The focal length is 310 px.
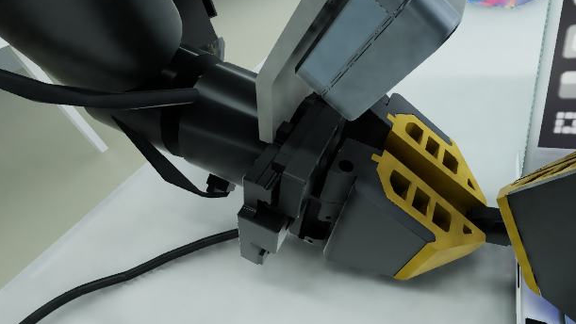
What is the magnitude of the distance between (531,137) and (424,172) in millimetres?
46

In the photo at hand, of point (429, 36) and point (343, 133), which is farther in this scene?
point (343, 133)

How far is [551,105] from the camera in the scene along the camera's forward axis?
12.0 cm

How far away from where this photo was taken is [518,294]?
109 millimetres

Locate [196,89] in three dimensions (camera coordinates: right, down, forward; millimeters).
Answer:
(-39, -31, 140)

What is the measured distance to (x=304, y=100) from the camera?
14.0 centimetres

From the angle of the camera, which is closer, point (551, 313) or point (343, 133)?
point (551, 313)

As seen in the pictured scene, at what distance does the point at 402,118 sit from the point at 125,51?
4.43 inches

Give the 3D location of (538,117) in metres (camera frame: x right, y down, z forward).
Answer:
(0.105, -0.019, 0.123)

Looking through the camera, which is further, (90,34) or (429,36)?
(90,34)

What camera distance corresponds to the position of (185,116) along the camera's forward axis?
143 millimetres

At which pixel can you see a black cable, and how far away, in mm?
[122,277], 194 mm

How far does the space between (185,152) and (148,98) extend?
3.3 cm

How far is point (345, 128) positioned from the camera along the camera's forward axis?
14.6cm

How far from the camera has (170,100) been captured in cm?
13.2

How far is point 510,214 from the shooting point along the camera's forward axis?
0.293ft

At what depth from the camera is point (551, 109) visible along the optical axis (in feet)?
0.396

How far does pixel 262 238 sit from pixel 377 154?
0.057 metres
